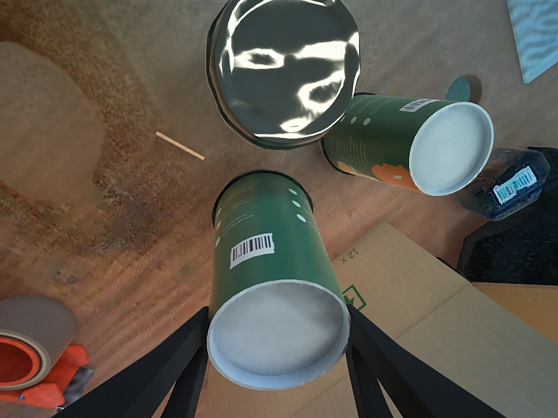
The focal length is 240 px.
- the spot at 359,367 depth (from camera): 3.5 inches.
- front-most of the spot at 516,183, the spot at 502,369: The spot at 502,369.
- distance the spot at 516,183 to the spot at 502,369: 9.1 inches.
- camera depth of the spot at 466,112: 5.7 inches.
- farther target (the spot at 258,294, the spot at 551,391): The spot at 551,391.
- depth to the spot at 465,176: 6.3 inches.
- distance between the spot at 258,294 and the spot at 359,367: 1.8 inches.
